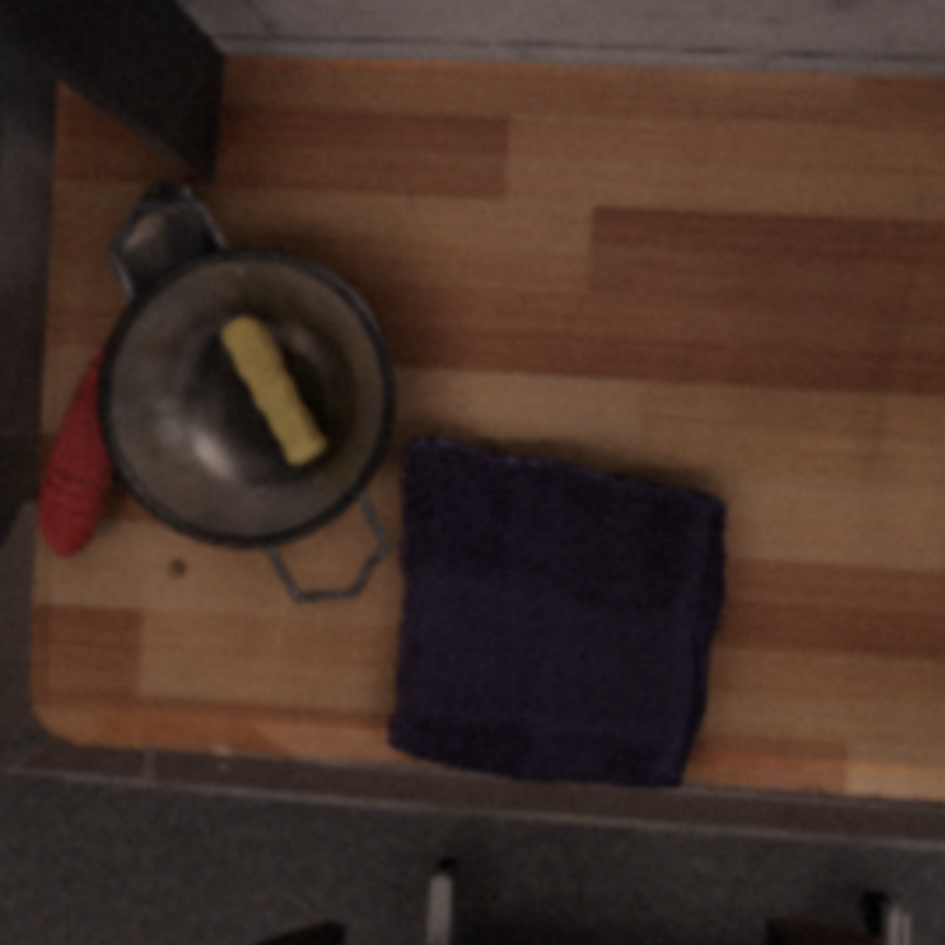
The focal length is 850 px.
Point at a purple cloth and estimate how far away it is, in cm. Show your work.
Position in the image: (589, 659)
Endpoints: (536, 779), (572, 462)
Apparent size = sqrt((572 - 536)^2 + (779 - 462)^2) = 319 px
Real size: about 10.6 cm
Distance = focal length * real size / apparent size = 850 * 10.6 / 319 = 28.2 cm
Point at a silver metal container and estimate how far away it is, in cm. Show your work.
Position in the image: (180, 474)
Endpoints: (98, 392), (394, 408)
Apparent size = sqrt((394 - 98)^2 + (408 - 392)^2) = 296 px
Real size: about 9.7 cm
Distance = focal length * real size / apparent size = 850 * 9.7 / 296 = 27.9 cm
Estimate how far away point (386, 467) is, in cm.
30.1
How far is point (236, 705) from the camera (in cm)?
30.3
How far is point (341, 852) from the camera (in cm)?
90.5
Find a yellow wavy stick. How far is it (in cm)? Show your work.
Position in the image: (285, 414)
Endpoints: (237, 318), (309, 458)
Apparent size = sqrt((309 - 237)^2 + (458 - 318)^2) = 157 px
Real size: about 5.3 cm
Distance = focal length * real size / apparent size = 850 * 5.3 / 157 = 28.7 cm
